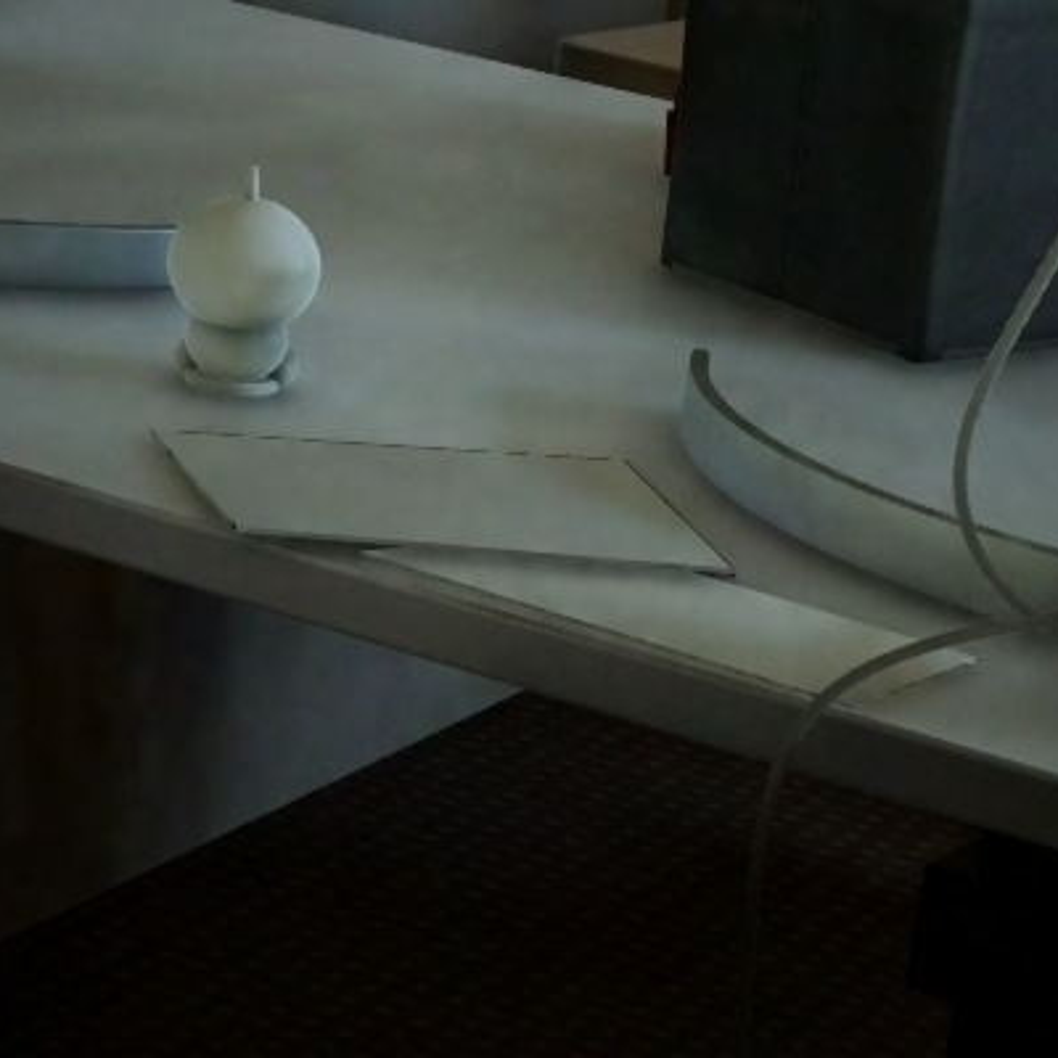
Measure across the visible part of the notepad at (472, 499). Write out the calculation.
Real span: about 14.5 cm
Endpoints: (187, 474), (687, 518)
Span in the image = sqrt((687 - 187)^2 + (518 - 474)^2) = 502 px
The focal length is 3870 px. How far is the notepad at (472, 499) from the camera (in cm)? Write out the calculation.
Distance from the camera = focal length * real span / span in the image = 3870 * 14.5 / 502 = 111.8 cm
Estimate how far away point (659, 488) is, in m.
1.18
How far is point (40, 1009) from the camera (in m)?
2.64
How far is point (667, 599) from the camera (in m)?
1.06
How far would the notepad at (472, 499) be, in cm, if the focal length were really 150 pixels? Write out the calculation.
Distance from the camera = focal length * real span / span in the image = 150 * 14.5 / 502 = 4.3 cm
